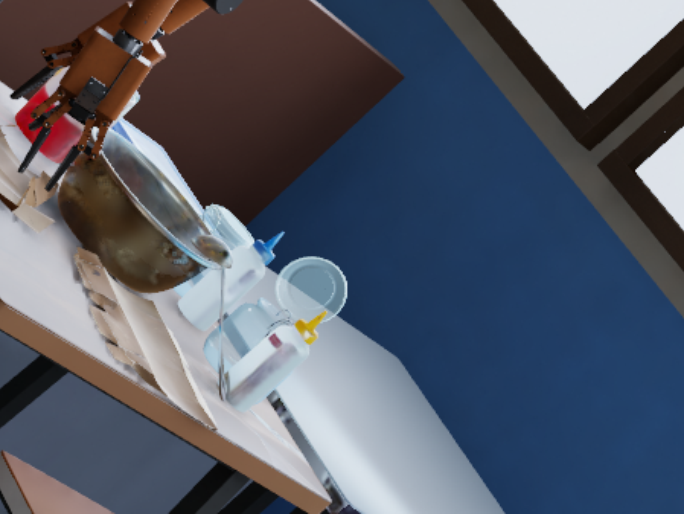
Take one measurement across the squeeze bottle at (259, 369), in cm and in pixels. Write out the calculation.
True size ≈ 12.8 cm
Edge pixels: (225, 401), (299, 335)
Apparent size = √((299 - 225)² + (401 - 335)²) = 99 px
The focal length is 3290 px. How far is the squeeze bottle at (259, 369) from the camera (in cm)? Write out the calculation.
Distance = focal length × true size / apparent size = 3290 × 12.8 / 99 = 425.4 cm
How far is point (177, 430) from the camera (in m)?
4.083
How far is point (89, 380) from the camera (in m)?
3.953
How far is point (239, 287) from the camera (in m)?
4.415
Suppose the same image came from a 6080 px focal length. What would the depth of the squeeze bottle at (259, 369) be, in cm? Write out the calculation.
Distance = focal length × true size / apparent size = 6080 × 12.8 / 99 = 786.1 cm
